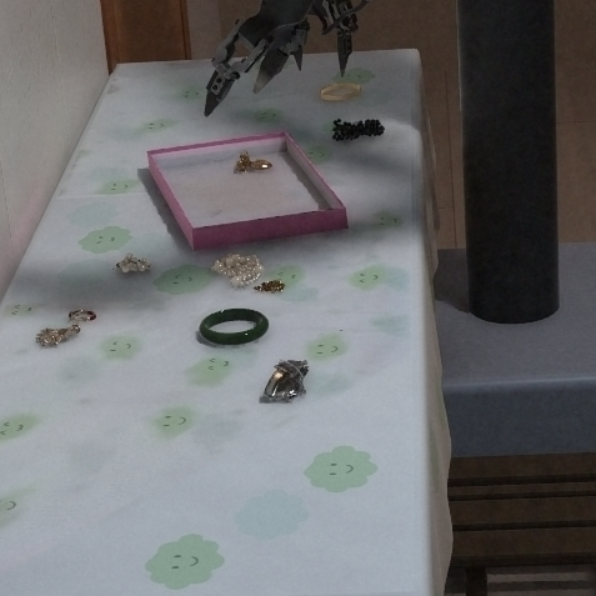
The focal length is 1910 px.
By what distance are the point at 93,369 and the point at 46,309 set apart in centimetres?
18.1

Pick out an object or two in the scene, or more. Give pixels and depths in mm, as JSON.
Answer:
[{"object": "wooden stool", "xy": [495, 496], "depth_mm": 2397}, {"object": "pink tray", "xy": [228, 214], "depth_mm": 2404}, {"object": "green jade bangle", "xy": [226, 314], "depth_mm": 2101}, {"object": "black bead necklace", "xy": [369, 124], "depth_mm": 2655}, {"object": "white pearl necklace", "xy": [230, 261], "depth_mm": 2236}, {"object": "silver wristwatch", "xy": [288, 389], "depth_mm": 1917}]

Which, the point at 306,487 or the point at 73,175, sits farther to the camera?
the point at 73,175

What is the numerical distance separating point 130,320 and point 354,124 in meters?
0.650

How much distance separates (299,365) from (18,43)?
66.8cm

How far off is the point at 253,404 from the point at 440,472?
0.678ft

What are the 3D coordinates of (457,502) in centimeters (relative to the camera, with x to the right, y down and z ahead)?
(20.0, 25.6, 237.6)

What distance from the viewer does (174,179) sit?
8.332ft

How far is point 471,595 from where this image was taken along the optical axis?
90.29 inches

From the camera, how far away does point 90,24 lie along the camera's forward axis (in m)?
2.889

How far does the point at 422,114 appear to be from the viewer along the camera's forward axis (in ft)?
9.285

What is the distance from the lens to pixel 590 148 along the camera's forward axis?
409.0 cm

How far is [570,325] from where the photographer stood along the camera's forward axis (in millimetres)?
2636

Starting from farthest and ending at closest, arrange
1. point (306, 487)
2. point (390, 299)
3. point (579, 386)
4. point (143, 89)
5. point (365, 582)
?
point (143, 89) → point (579, 386) → point (390, 299) → point (306, 487) → point (365, 582)

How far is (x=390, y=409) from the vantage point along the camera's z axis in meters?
1.885

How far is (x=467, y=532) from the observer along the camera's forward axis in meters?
2.308

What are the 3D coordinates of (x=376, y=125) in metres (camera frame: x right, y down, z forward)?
(0.110, -0.240, 2.659)

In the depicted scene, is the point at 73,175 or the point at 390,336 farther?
the point at 73,175
